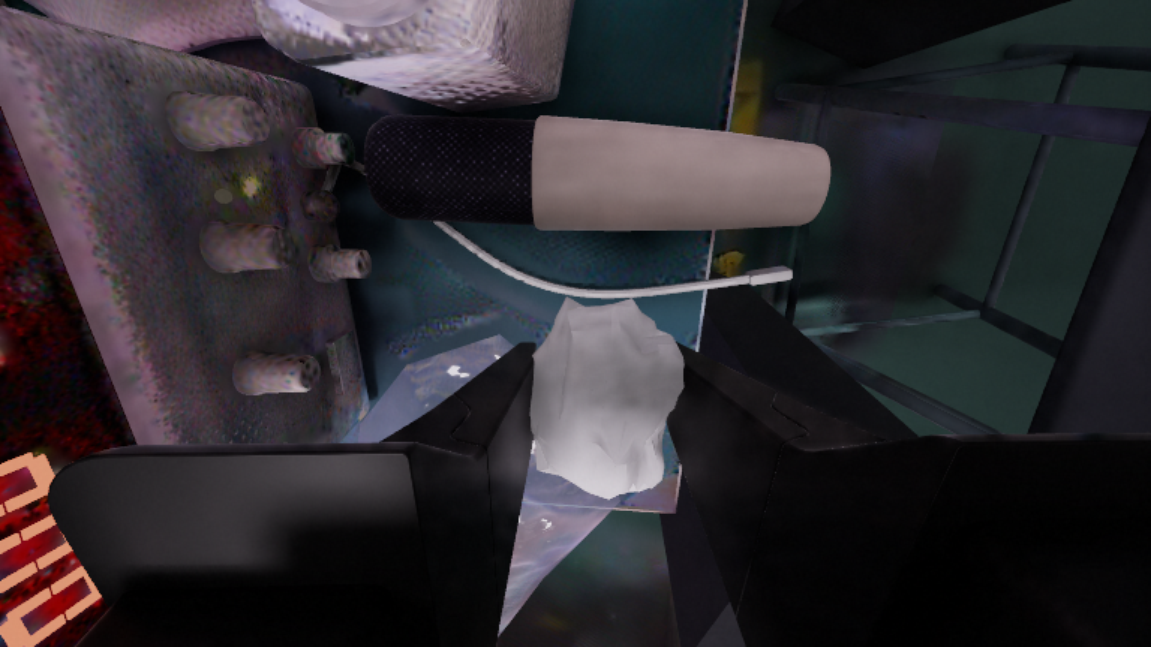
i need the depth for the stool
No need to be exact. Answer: 31 centimetres
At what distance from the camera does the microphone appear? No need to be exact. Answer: 13 centimetres
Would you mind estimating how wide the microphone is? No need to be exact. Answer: 3 centimetres
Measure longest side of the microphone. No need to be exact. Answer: 14 centimetres
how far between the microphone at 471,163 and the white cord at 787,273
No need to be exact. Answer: 12 centimetres
